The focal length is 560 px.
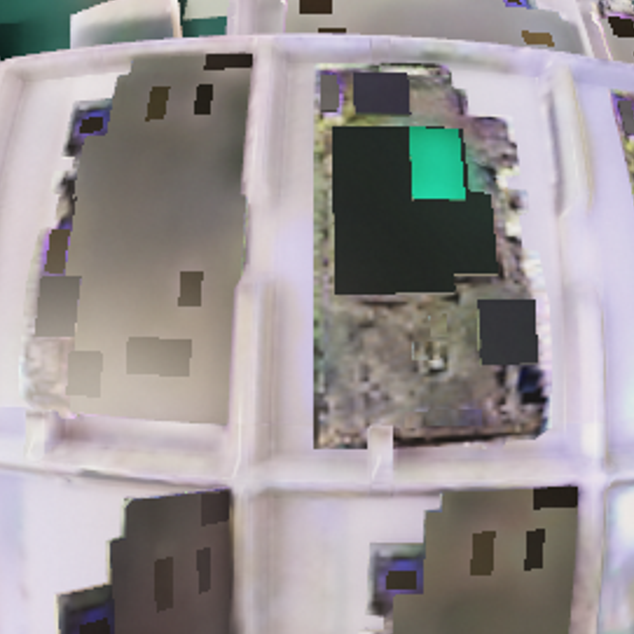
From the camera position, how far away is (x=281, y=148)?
0.435 feet

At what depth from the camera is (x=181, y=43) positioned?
5.24 inches

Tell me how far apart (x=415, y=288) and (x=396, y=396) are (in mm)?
24

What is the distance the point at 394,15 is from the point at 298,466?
0.131 m

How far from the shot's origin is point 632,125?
130 millimetres

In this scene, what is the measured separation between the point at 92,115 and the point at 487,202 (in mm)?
104

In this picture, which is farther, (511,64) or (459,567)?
(511,64)

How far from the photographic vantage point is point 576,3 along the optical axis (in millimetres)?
148

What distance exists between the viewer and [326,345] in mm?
123

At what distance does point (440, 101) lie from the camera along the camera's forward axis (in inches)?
5.23

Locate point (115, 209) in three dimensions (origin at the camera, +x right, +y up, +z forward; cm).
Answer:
(-4.9, 2.6, 12.8)

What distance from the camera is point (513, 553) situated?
0.112 m

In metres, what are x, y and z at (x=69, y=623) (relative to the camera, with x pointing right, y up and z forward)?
(-0.039, -0.048, 0.073)

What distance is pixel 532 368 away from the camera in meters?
0.120

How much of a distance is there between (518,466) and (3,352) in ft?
0.414

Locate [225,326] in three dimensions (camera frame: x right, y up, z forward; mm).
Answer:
(-20, -2, 122)

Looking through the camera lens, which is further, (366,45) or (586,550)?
(366,45)

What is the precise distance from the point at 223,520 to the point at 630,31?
0.191 m

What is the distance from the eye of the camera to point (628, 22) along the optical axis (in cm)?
15.1

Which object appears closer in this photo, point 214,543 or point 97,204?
point 214,543

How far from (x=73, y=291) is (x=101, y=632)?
0.078m
